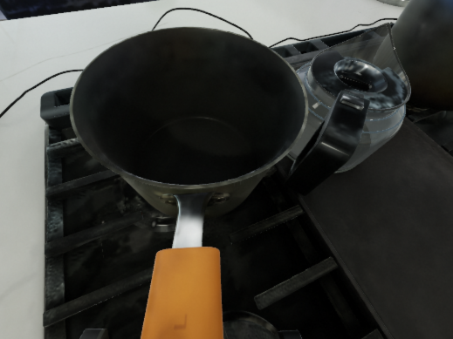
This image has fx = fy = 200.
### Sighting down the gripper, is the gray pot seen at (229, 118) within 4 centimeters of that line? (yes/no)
No.

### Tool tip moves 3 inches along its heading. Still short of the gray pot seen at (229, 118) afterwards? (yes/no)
Yes.

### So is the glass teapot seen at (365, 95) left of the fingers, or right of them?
Right.

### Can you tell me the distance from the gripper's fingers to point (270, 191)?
19.7 centimeters.

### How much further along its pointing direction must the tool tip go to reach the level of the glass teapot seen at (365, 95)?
13.3 centimeters.

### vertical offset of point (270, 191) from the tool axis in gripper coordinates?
Down 1.3 centimeters.

